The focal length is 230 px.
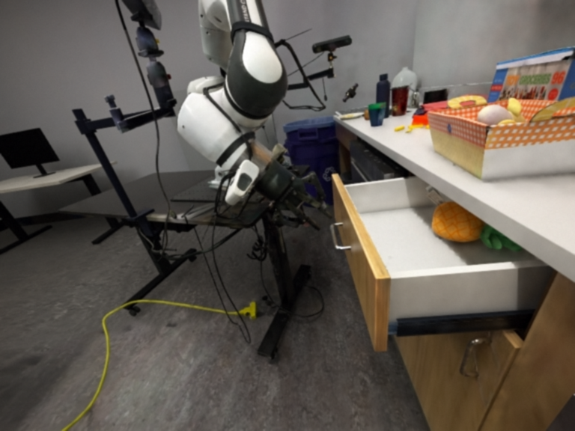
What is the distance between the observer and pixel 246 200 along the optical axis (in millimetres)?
482

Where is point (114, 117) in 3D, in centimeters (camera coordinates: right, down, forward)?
(-37.1, -21.1, 48.8)

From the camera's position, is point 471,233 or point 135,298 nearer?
point 471,233

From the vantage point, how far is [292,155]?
2.191 m

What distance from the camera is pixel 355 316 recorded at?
3.910ft

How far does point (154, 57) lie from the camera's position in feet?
1.330

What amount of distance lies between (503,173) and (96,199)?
1663mm

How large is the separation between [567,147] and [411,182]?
12.07 inches

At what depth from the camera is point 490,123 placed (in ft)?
1.377

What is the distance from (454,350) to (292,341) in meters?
0.788

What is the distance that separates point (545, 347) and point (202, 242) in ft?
7.189

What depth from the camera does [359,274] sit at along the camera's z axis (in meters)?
0.406

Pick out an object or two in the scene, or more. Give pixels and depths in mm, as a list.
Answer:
- dark red container (399, 103): 1245 mm

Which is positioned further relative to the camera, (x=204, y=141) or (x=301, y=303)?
(x=301, y=303)

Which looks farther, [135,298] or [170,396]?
[135,298]

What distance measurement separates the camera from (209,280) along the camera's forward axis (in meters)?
1.648

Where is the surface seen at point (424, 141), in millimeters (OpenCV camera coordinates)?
(428, -232, 710)

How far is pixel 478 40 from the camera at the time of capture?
111.0 centimetres
